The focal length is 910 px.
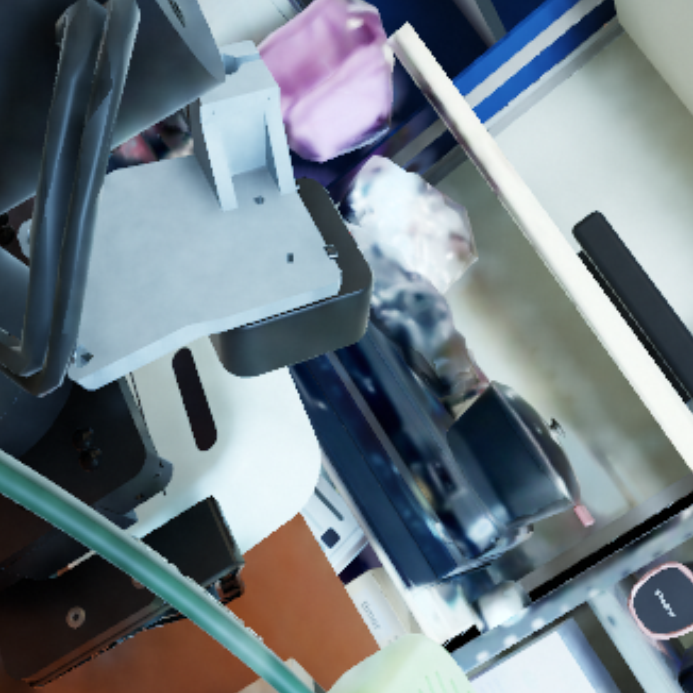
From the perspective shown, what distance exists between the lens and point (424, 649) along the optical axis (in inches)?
11.23

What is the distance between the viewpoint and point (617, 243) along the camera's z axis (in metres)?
1.306

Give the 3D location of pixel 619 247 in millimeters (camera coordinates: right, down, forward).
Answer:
(383, -134, 1303)

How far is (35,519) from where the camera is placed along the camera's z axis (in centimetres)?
21.7

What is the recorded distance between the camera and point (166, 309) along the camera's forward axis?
0.217 m

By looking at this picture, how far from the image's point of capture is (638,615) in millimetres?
1327

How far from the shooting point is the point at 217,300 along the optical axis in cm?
21.8

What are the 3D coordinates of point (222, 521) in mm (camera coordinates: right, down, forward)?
(-32, 45, 231)

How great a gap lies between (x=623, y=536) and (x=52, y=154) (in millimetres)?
1678

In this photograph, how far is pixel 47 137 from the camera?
0.424 ft

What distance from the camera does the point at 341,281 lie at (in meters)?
0.232

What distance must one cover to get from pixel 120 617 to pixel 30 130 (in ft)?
0.411

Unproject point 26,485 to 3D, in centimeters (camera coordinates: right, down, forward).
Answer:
(-4.0, 1.8, 11.4)

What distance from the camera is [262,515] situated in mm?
283
